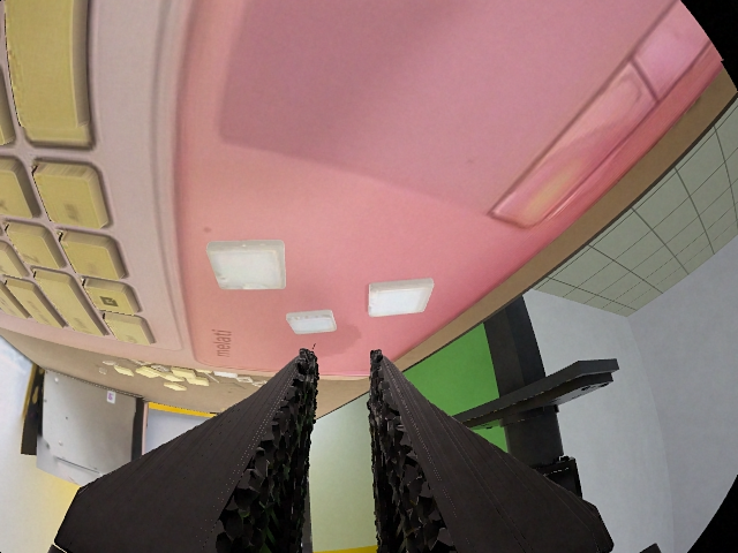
**Question:** What's the z-distance of the white square slab at x=328, y=322 from the camera (m)? Number only.
**Answer:** 0.086

**Question:** Could you estimate how far the surface at x=431, y=245 is from the camera (m)? Number only.
**Answer:** 0.066

**Question:** closest to cam between the surface at x=273, y=385 and the surface at x=108, y=498?
**Answer:** surface at x=108, y=498

**Question:** Guess how far the surface at x=96, y=487 is from the lens. I need it in m. Number only.
**Answer:** 0.022

**Question:** From this vantage point, how far off is the surface at x=397, y=40 (m)? Number only.
**Answer:** 0.030

**Question:** What's the distance from my viewpoint to the surface at x=271, y=331 (m)? Number only.
**Answer:** 0.093

**Question:** Please tell me the depth of the surface at x=117, y=334 as seen from the camera. I need it in m. Number only.
**Answer:** 0.083

